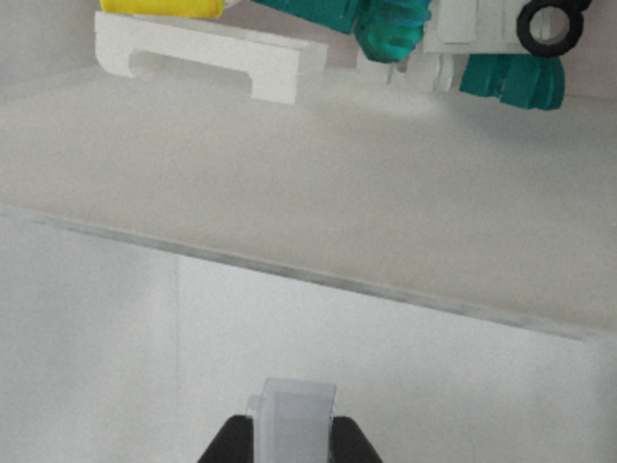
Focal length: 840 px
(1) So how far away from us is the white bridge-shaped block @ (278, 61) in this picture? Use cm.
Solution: The camera sees the white bridge-shaped block @ (278, 61) at a depth of 10.9 centimetres.
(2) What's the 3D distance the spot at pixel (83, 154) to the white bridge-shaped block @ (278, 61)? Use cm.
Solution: The 3D distance between the spot at pixel (83, 154) and the white bridge-shaped block @ (278, 61) comes to 3.4 centimetres.
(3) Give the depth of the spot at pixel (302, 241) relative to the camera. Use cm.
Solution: The spot at pixel (302, 241) lies at roughly 6.8 centimetres from the camera.
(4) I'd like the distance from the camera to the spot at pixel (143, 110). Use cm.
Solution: The picture puts the spot at pixel (143, 110) at a depth of 10.4 centimetres.
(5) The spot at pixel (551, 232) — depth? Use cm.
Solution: The estimated depth of the spot at pixel (551, 232) from the camera is 7.3 centimetres.
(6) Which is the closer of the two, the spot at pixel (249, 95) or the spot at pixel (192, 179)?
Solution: Of the spot at pixel (249, 95) and the spot at pixel (192, 179), nearest the camera position is the spot at pixel (192, 179).
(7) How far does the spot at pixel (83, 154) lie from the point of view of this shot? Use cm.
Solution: From the viewpoint of this photo, the spot at pixel (83, 154) is 8.6 centimetres away.
